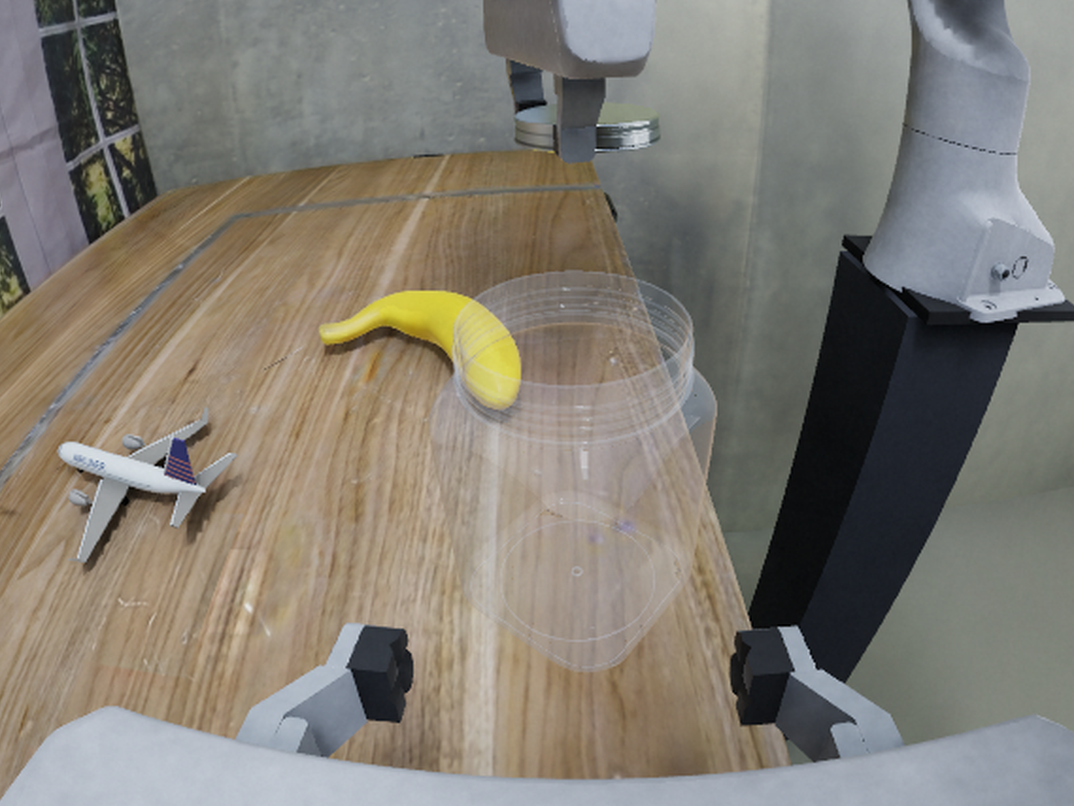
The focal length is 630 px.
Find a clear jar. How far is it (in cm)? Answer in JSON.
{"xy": [587, 476], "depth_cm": 17.6}
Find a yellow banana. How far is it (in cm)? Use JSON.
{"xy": [419, 306], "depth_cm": 42.1}
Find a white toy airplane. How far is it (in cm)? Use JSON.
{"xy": [157, 482], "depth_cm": 28.2}
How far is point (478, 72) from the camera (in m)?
0.86
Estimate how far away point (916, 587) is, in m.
1.24
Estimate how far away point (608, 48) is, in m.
0.22
